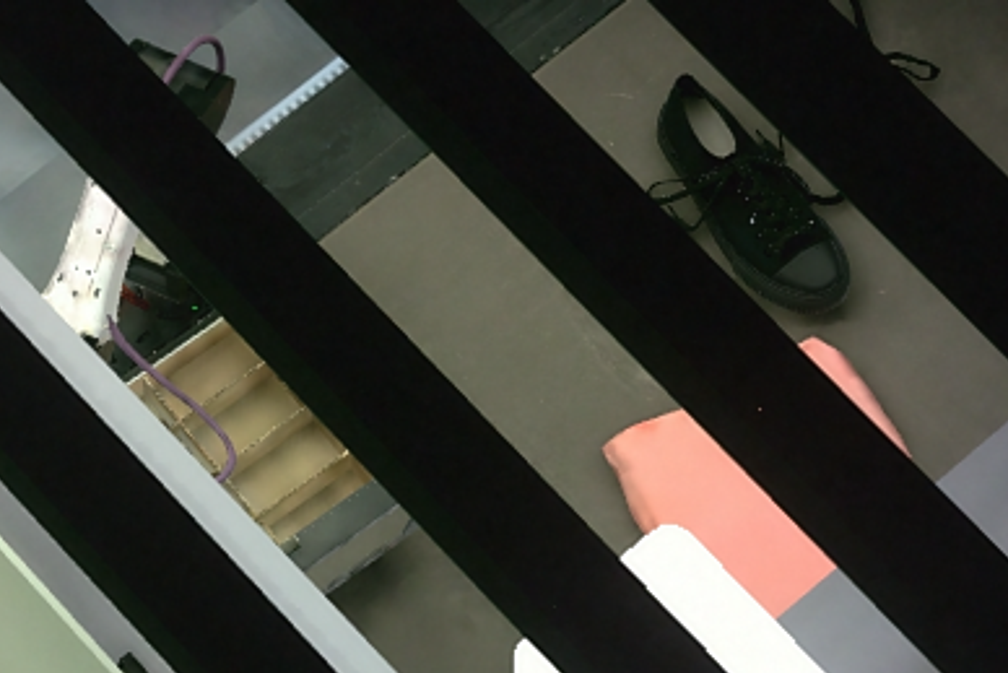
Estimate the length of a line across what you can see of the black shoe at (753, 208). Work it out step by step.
Actual size ≈ 23.8 cm
Opposite edges: (657, 123), (846, 291)
Size in pixels = √((846 - 657)² + (291 - 123)²) = 253 px
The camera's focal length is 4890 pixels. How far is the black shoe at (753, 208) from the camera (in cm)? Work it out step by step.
Distance from the camera = focal length × actual size / size in pixels = 4890 × 23.8 / 253 = 460.0 cm
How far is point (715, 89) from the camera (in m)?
4.580
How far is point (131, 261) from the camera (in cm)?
434.7
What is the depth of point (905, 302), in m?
4.498
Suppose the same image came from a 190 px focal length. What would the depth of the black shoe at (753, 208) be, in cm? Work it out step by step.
Distance from the camera = focal length × actual size / size in pixels = 190 × 23.8 / 253 = 17.9 cm
